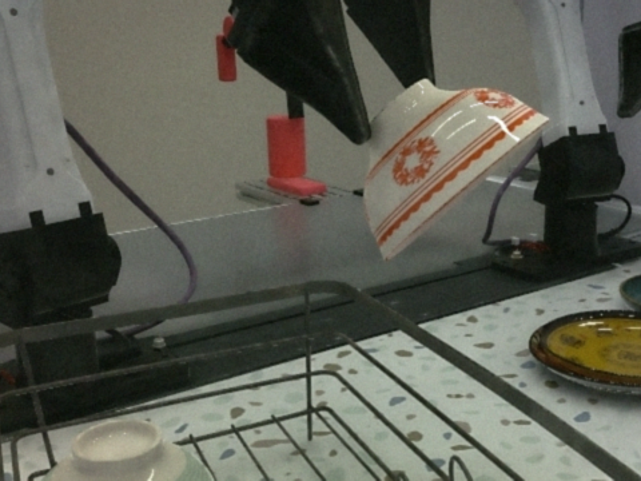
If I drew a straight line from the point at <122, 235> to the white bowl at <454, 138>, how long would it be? 883mm.
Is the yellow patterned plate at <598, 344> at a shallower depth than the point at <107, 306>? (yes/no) Yes.
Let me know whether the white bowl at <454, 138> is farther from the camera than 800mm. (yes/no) No.
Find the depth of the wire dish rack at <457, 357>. 474mm.
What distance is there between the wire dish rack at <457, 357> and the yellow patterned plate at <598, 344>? 319mm.
